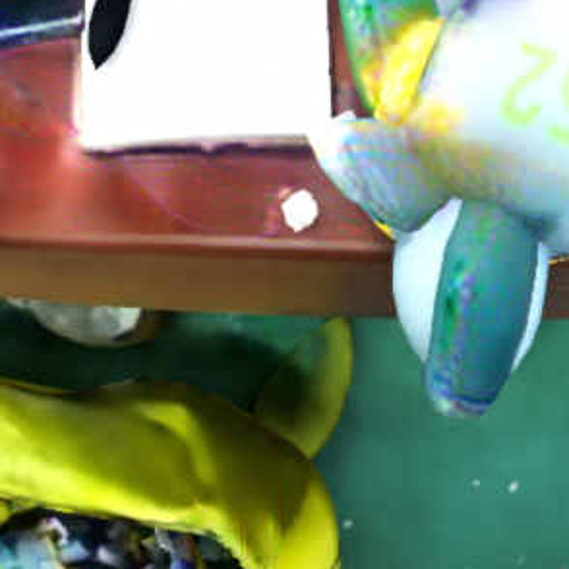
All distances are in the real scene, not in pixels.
How much is the distance from pixel (446,204) to pixel (548,142)?
0.033m.
distance camera pixel (55,525)
0.569m.
What's the z-distance of pixel (24,405) from the camera?
0.493m.
How far away from the viewer does pixel (564,159) sit?
0.120m.
Along the viewing direction, how far away is pixel (368,544)?
0.789m.
